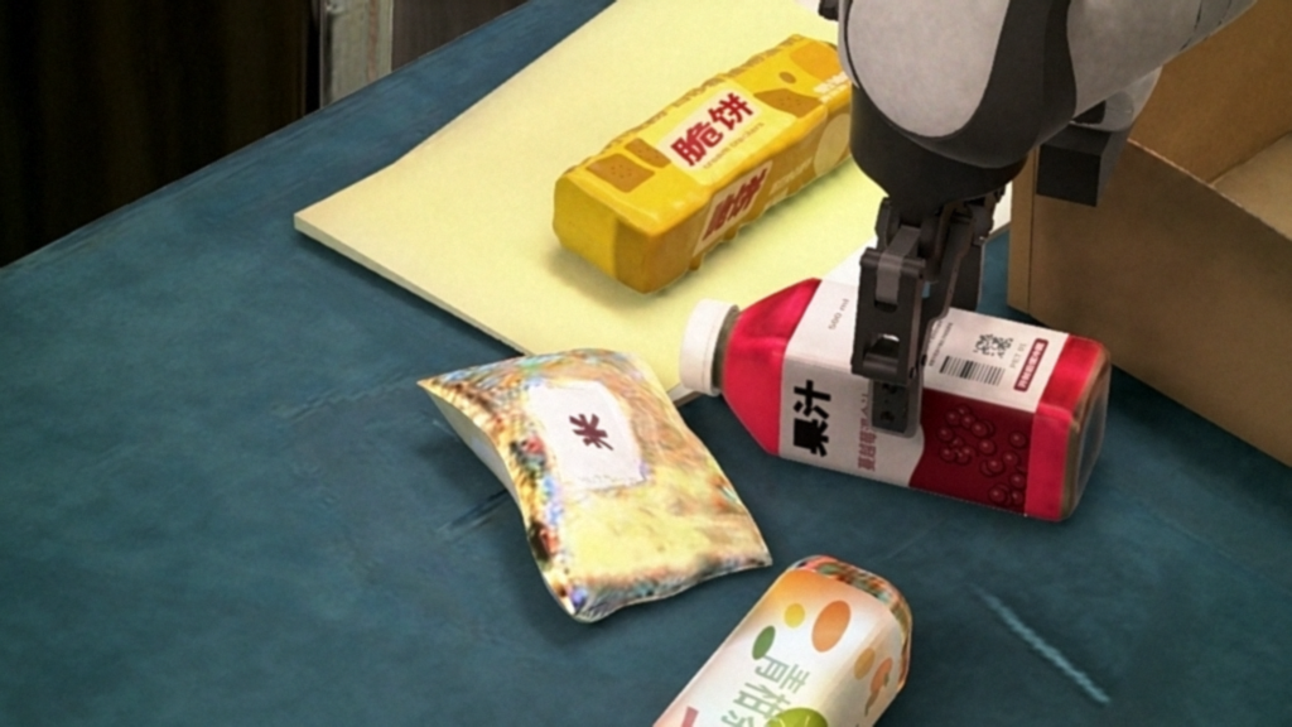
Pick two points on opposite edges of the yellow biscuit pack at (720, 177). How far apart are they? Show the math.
Real size ≈ 6.6 cm
Opposite edges: (671, 103), (749, 221)
Size in the image = sqrt((749 - 671)^2 + (221 - 103)^2) = 141 px
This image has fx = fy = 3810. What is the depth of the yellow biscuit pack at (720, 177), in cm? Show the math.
Depth = focal length * real size / size in the image = 3810 * 6.6 / 141 = 178.3 cm
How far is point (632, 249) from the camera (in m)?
1.731
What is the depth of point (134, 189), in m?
2.112
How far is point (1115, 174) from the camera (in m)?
1.673
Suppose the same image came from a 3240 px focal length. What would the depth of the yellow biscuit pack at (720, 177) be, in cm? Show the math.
Depth = focal length * real size / size in the image = 3240 * 6.6 / 141 = 151.7 cm
